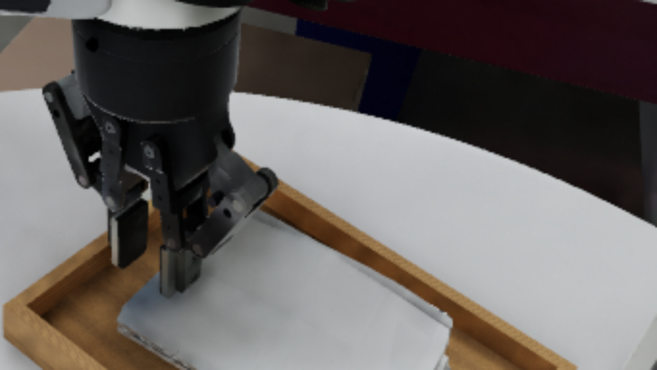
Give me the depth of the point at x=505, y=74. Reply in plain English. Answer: Close to 215 cm.
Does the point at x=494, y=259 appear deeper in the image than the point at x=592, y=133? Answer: No.
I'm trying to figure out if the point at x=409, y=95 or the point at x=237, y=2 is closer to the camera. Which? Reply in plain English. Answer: The nearer one is the point at x=237, y=2.
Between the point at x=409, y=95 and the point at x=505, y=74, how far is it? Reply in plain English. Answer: Straight line: 23 cm.
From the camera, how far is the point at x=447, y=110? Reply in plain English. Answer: The depth is 203 cm.
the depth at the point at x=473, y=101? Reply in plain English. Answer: Its depth is about 206 cm.
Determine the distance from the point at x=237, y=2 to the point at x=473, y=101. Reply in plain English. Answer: I'd say 167 cm.
